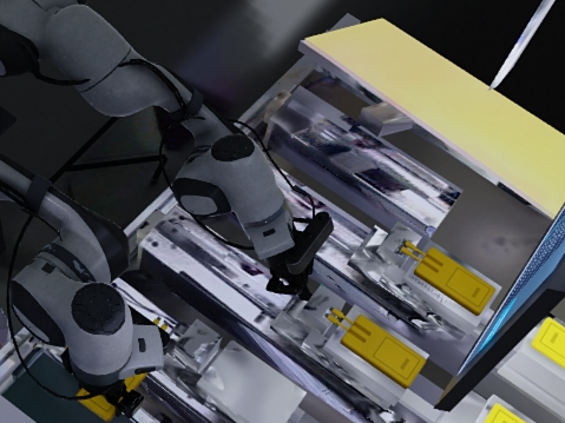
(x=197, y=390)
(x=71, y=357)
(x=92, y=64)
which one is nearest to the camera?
(x=71, y=357)

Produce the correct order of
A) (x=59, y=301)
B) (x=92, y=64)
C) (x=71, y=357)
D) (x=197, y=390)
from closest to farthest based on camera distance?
(x=59, y=301) < (x=71, y=357) < (x=92, y=64) < (x=197, y=390)

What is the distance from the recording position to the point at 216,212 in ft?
5.117

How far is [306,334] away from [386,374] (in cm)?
17.4

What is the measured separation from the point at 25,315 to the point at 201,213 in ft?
1.445

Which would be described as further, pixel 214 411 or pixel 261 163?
pixel 214 411

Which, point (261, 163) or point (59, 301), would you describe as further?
point (261, 163)

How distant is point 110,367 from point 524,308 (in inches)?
21.89

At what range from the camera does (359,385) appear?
1.707 m

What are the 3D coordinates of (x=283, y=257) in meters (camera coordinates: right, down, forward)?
(0.002, 0.079, 1.619)

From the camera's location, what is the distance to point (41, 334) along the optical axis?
1.222 meters

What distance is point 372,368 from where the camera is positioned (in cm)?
166.3

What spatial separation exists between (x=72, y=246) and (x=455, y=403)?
2.132 feet

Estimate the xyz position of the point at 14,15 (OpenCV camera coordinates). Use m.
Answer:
(-0.412, -0.302, 1.442)

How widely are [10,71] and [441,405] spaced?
0.857m

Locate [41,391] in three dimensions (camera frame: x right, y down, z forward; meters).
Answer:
(-0.405, 0.304, 1.555)

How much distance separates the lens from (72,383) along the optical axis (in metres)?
1.572

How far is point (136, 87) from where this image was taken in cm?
147.1

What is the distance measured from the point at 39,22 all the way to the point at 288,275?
1.959 feet

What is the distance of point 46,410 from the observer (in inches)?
60.64

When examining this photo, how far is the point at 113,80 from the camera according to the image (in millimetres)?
1450

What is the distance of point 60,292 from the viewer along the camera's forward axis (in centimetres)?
118.9

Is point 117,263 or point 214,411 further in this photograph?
point 214,411
